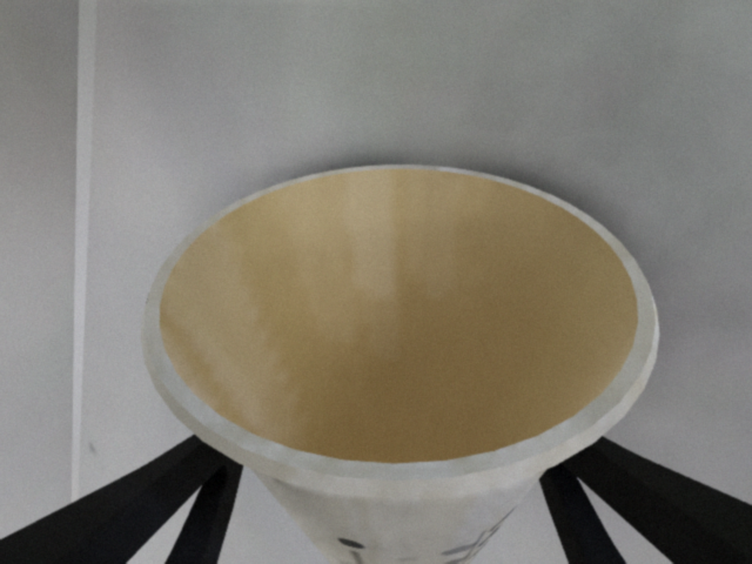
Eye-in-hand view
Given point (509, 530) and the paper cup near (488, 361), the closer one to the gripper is the paper cup near (488, 361).
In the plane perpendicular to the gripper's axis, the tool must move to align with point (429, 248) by one centimetre right and five centimetres up.
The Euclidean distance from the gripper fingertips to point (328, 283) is five centimetres.
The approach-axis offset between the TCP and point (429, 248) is two centimetres.
